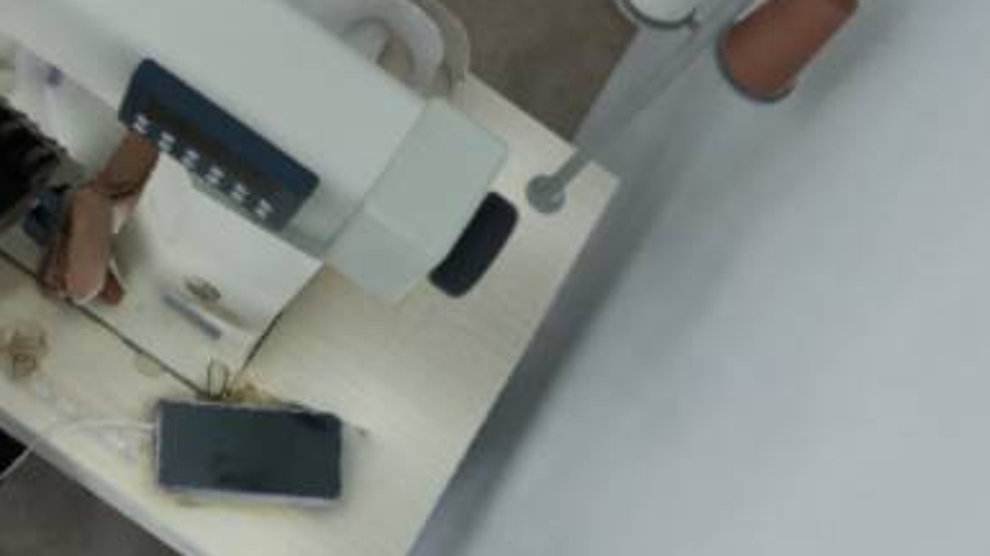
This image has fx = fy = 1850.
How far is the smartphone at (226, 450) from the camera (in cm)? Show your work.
Actual size ≈ 16.2 cm
Edge pixels: (154, 446), (343, 457)
Size in the image = √((343 - 154)² + (457 - 446)²) = 189 px
Distance = focal length · actual size / size in the image = 1850 · 16.2 / 189 = 158.6 cm
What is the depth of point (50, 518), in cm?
229.7
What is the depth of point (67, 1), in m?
1.20
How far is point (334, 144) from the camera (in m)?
1.21
